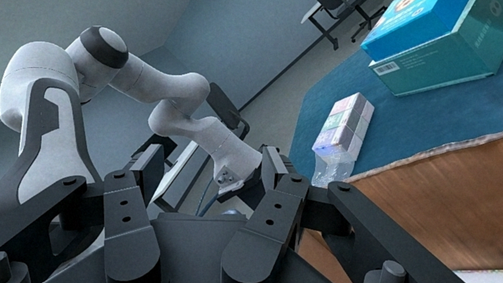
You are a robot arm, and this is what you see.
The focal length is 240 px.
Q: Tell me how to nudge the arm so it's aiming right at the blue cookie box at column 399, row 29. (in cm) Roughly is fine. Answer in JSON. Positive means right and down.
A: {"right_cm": 31, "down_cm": -11}
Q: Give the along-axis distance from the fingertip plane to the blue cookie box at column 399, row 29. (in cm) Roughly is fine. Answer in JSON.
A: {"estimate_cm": 30}
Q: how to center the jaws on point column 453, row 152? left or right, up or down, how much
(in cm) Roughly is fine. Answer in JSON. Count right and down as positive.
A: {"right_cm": 16, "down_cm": 0}
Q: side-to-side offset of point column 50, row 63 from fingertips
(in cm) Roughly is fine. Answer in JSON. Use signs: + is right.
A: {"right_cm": -29}
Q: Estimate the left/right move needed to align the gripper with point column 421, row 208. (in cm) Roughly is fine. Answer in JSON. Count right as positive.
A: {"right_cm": 16}
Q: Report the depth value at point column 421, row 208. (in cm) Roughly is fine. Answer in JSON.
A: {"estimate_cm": 19}
